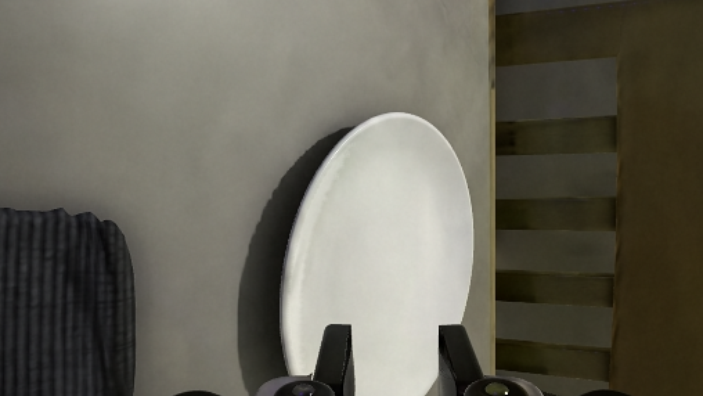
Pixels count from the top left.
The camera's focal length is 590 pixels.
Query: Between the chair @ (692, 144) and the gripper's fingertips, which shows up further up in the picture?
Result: The chair @ (692, 144) is further up in the picture.
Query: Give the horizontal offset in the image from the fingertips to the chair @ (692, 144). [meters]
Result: Best guess: 0.198 meters to the right.
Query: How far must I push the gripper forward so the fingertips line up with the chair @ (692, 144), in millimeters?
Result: About 238 millimeters along the axis.
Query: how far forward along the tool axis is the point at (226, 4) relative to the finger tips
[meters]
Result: 0.047 meters from the fingertips.
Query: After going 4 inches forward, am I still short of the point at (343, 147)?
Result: no
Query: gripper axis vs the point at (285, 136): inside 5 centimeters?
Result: no
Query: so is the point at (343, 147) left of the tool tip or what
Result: yes
